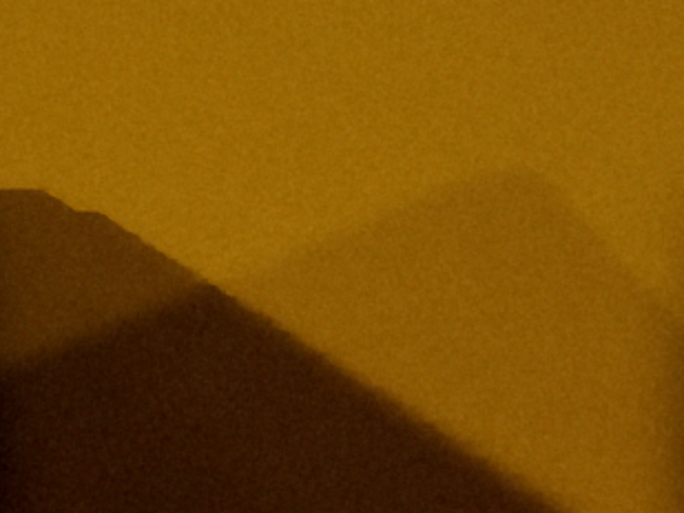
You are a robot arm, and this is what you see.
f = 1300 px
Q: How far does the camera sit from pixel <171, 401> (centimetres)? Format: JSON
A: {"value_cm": 7.5}
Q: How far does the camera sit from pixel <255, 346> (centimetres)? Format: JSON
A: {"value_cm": 7.6}
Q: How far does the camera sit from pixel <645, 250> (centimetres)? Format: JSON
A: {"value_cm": 8.1}
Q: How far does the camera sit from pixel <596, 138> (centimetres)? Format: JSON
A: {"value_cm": 8.3}
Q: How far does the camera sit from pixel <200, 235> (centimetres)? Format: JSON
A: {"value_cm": 7.7}
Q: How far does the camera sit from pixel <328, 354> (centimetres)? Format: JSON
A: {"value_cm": 7.6}
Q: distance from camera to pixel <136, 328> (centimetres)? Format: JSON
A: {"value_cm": 7.6}
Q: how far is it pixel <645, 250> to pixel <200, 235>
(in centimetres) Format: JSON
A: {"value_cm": 2.7}
